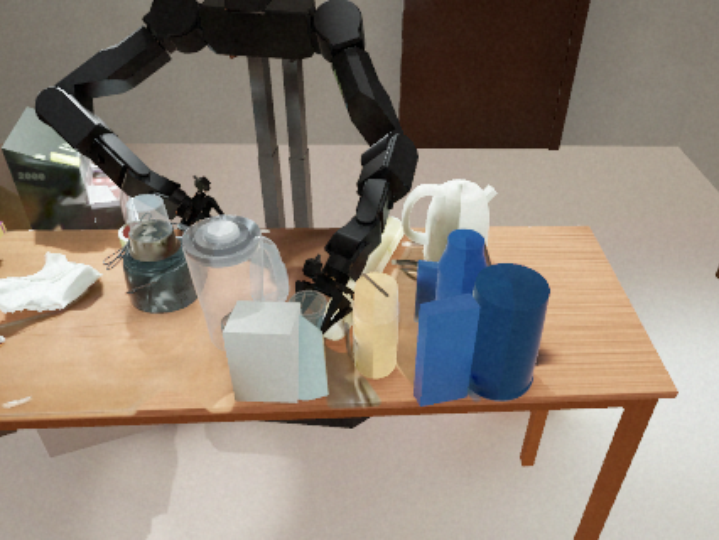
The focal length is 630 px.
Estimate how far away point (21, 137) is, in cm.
160.5
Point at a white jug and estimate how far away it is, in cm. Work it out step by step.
Position in the image: (448, 215)
Opposite edges: (401, 221), (489, 221)
Span in pixels = 489 - 401 = 88 px
Physical span ≈ 19.9 cm
Distance = focal length · physical span / span in pixels = 630 · 19.9 / 88 = 142.5 cm
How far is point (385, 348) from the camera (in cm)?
118.7
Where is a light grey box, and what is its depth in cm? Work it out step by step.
Position in the image: (259, 324)
Opposite edges: (226, 350), (298, 352)
Span in pixels = √((298 - 226)² + (352 - 350)²) = 72 px
Physical span ≈ 12.3 cm
Distance = focal length · physical span / span in pixels = 630 · 12.3 / 72 = 107.6 cm
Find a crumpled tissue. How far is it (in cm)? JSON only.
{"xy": [48, 289], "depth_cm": 134.1}
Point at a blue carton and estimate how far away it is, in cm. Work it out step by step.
Position in the image: (449, 361)
Opposite edges: (417, 348), (473, 352)
Span in pixels = √((473 - 417)² + (352 - 348)²) = 56 px
Physical span ≈ 10.4 cm
Distance = focal length · physical span / span in pixels = 630 · 10.4 / 56 = 117.0 cm
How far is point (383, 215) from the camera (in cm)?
132.3
